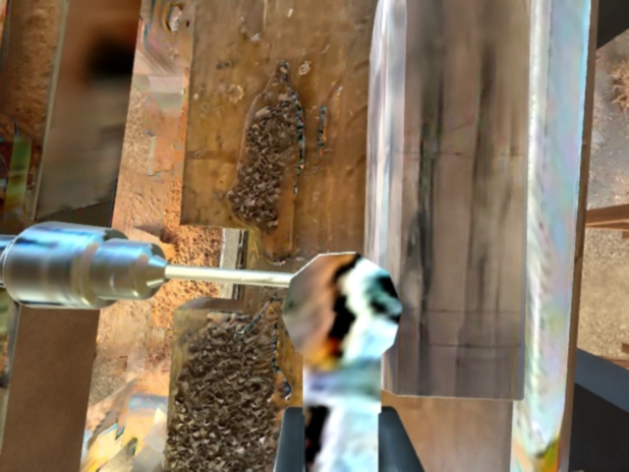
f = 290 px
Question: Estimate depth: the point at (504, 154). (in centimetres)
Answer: 13.4 cm

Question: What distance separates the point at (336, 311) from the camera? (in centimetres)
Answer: 8.1 cm

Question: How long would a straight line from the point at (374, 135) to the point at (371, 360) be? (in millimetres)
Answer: 128 mm

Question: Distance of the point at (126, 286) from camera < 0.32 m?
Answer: yes

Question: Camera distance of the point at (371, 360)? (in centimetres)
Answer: 8.1 cm

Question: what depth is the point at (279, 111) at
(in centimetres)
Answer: 20.1 cm

